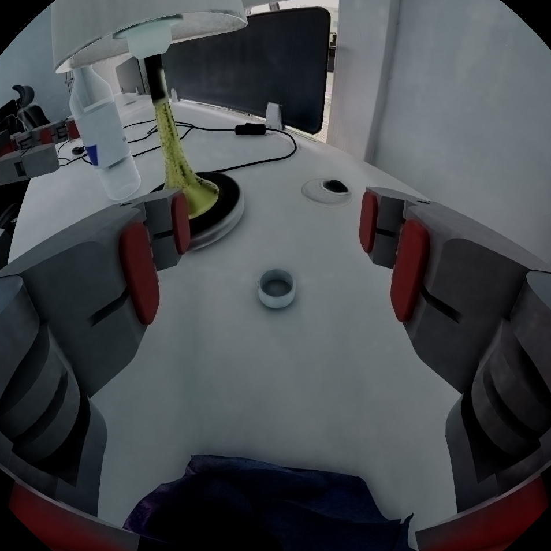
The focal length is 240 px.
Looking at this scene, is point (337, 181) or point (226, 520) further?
point (337, 181)

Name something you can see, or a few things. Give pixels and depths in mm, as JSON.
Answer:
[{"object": "divider panel", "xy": [127, 71], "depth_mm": 921}, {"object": "clear water bottle", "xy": [116, 159], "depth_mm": 258}, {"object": "dark blue cloth", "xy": [181, 514], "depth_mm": 63}]

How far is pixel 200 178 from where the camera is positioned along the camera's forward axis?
0.254m

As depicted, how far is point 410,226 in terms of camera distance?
65 millimetres

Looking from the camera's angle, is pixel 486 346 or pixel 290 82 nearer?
pixel 486 346

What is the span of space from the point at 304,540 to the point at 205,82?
83.0cm

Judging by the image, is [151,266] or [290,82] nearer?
[151,266]

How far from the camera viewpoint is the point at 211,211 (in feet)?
0.817

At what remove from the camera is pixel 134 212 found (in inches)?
2.71

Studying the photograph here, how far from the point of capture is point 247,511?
0.080 metres

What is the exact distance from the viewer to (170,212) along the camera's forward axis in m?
0.105

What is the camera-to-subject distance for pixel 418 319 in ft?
0.197

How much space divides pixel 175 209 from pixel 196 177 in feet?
0.531

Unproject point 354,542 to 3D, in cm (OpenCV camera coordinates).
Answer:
(4.2, 14.4, 6.9)

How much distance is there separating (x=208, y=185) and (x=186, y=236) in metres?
0.153

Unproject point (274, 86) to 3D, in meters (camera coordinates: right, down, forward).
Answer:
(-0.003, -0.361, 0.371)

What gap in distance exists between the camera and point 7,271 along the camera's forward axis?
0.030 meters

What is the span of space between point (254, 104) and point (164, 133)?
1.157 ft
